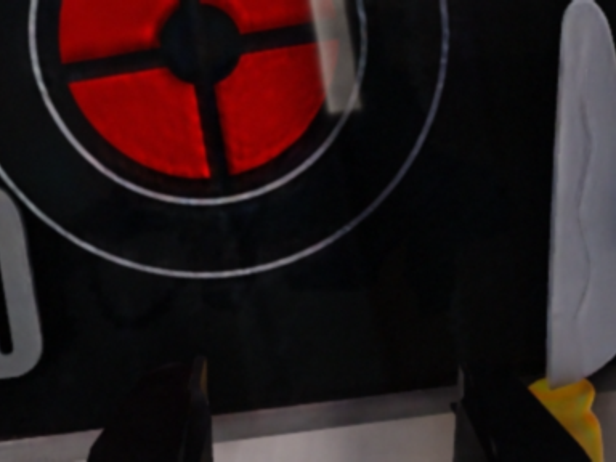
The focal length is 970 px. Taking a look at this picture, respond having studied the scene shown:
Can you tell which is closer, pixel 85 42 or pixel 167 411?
pixel 167 411

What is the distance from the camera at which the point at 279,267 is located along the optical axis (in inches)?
7.57

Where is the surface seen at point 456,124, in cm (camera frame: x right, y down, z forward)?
(2.8, -2.0, 18.2)

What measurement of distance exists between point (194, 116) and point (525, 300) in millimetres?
75

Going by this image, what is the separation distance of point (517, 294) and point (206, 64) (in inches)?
2.99

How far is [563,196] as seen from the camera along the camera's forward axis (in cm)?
17.9

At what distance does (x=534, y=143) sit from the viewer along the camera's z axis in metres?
0.183

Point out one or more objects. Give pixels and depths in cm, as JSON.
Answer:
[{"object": "utensil", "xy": [587, 239], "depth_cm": 18.3}]

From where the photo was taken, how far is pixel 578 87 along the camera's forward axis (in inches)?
6.80

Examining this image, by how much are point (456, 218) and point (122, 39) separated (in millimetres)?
71

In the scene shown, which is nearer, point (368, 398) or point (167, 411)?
point (167, 411)

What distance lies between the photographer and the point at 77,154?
185mm

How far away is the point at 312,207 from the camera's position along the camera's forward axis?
0.188m

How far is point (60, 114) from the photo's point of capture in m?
0.182

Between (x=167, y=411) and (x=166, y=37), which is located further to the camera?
(x=166, y=37)

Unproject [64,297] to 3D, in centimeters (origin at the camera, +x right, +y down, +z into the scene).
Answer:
(-4.9, 1.3, 19.5)

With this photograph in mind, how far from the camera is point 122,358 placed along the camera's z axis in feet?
0.654
